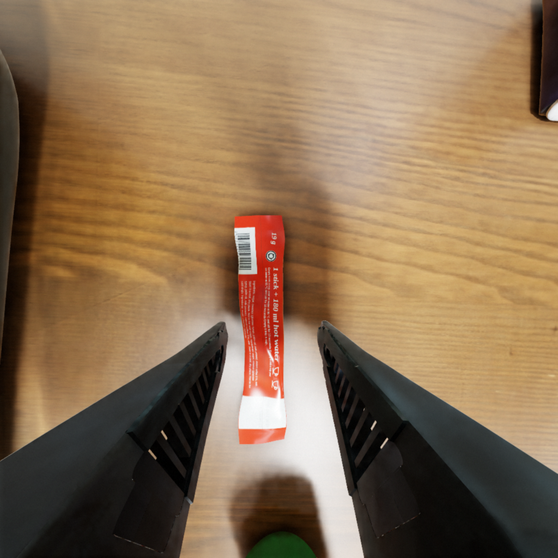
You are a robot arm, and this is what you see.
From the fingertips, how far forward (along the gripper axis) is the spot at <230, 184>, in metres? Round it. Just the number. 0.06
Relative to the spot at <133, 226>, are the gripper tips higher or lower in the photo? lower
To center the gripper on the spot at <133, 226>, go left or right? left
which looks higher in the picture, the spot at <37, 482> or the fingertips the fingertips
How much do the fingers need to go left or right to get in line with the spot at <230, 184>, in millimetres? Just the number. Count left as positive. +30
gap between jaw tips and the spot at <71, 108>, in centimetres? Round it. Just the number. 20
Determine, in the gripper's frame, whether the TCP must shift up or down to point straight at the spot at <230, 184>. up
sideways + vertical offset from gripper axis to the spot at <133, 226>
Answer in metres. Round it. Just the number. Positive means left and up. (+0.10, +0.05)
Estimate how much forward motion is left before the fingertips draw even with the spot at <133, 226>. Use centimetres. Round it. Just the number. 5
